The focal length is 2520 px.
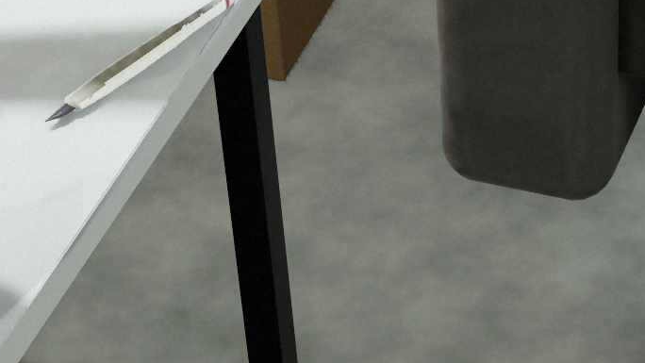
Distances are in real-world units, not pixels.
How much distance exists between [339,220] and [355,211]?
0.79 inches

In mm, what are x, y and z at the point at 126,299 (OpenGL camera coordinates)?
(-192, -116, -2472)

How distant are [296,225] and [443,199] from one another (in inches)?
5.98

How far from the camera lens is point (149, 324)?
2.44 metres

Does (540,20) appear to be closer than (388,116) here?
Yes

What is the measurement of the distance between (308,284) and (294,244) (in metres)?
0.06

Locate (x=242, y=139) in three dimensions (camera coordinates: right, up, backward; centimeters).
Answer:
(-5.8, 3.1, -183.8)

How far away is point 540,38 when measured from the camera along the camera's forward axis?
124.6 cm

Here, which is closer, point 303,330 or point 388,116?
point 303,330

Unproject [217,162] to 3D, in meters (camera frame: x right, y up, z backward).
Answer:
(-0.109, 0.020, -2.619)

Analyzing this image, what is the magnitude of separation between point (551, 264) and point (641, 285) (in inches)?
3.62

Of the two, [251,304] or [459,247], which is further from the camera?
[459,247]

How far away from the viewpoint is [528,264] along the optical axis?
2.47 meters

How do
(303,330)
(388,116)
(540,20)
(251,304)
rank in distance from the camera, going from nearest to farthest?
(540,20), (251,304), (303,330), (388,116)

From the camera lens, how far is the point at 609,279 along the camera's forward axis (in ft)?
8.03

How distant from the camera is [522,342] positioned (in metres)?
2.39

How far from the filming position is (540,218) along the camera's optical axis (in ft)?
8.27

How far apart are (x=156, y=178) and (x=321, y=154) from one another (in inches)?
6.82

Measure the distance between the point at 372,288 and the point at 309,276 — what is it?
2.55 inches

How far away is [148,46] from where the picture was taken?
1.54m

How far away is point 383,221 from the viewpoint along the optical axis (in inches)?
99.73

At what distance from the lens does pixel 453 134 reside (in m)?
1.31

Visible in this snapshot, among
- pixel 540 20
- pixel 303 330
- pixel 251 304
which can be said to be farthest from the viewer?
pixel 303 330
